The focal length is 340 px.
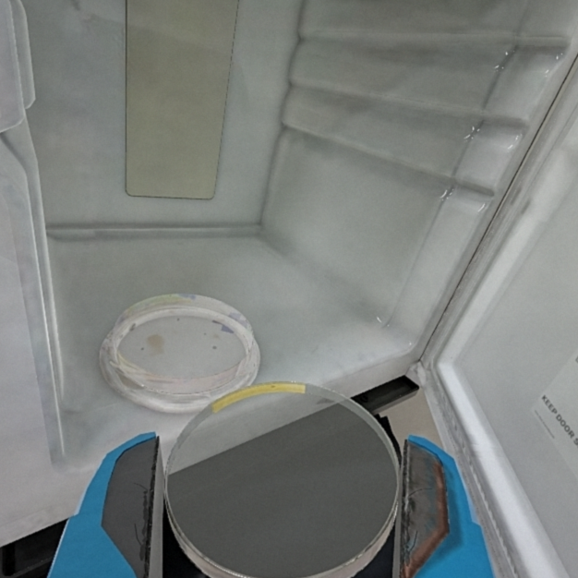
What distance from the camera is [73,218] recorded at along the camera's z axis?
35.0 cm

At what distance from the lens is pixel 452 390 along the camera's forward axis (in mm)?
253

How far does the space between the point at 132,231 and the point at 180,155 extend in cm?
9.9

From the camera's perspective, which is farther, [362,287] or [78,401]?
[362,287]

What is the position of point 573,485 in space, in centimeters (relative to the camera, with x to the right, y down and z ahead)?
(12.8, 8.8, 15.4)

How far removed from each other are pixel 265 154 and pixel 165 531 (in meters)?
0.39

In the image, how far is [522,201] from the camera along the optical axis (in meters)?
0.23

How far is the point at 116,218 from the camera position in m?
0.37

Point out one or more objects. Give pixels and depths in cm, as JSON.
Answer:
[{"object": "petri dish lid", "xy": [290, 490], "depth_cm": 12.3}]

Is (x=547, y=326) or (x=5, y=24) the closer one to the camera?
(x=5, y=24)

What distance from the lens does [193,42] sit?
1.082ft

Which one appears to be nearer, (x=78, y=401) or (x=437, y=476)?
(x=437, y=476)

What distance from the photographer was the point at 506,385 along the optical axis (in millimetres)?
210

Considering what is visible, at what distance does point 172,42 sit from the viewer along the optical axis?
0.32 meters

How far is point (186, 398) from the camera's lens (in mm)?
195

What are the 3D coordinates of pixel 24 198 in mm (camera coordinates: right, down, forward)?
(-73, -25, 94)

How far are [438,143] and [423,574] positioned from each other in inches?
10.65

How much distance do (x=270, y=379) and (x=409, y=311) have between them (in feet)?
0.49
